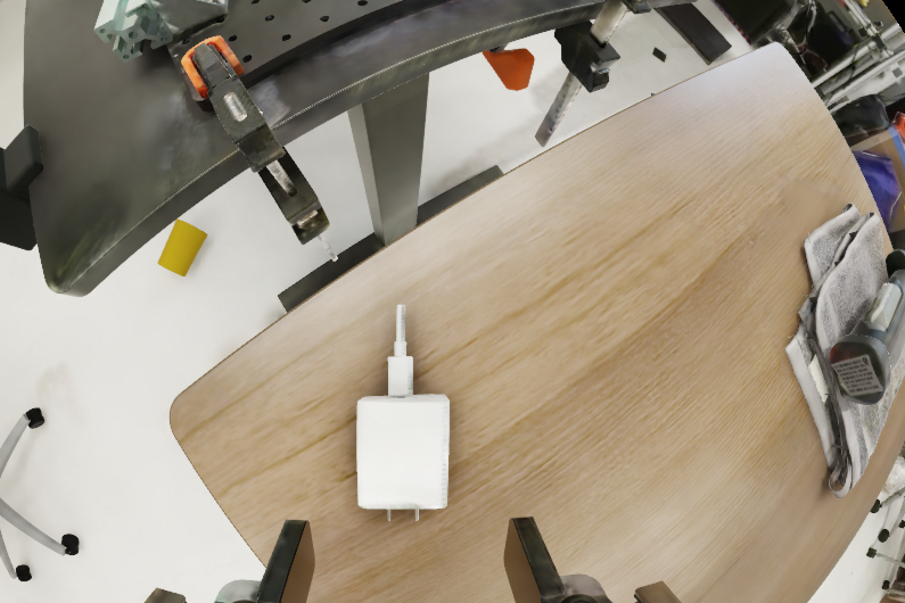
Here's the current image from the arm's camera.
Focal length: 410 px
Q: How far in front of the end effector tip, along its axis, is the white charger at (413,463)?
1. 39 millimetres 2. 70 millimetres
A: 1. 39 millimetres
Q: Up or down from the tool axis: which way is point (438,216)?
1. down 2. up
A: 2. up
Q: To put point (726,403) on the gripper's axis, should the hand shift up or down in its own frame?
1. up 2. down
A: 1. up
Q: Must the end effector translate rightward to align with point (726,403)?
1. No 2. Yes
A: 2. Yes
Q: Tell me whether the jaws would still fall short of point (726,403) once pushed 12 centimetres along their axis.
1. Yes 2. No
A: 2. No
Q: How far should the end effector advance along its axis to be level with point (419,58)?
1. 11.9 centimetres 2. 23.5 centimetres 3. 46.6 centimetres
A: 1. 11.9 centimetres
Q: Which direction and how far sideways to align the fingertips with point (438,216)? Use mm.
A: 16 millimetres to the right
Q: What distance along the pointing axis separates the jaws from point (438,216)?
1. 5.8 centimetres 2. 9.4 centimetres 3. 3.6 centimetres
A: 2. 9.4 centimetres
